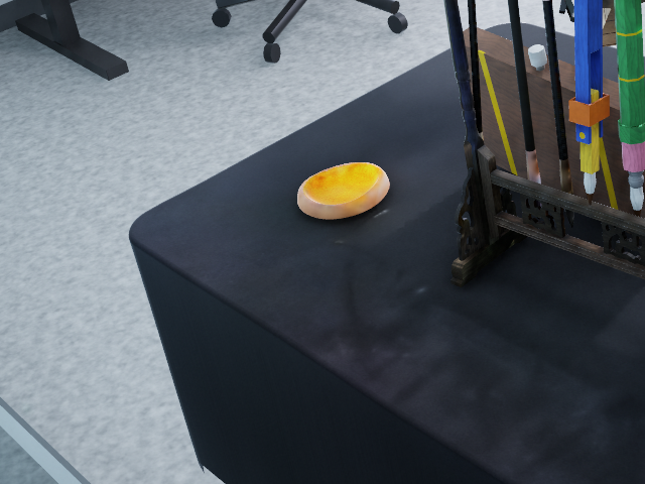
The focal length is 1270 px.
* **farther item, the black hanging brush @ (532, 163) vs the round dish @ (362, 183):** round dish
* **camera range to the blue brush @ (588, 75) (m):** 1.05
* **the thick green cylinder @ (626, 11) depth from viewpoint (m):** 0.99
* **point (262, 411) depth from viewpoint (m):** 1.36
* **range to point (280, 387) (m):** 1.29
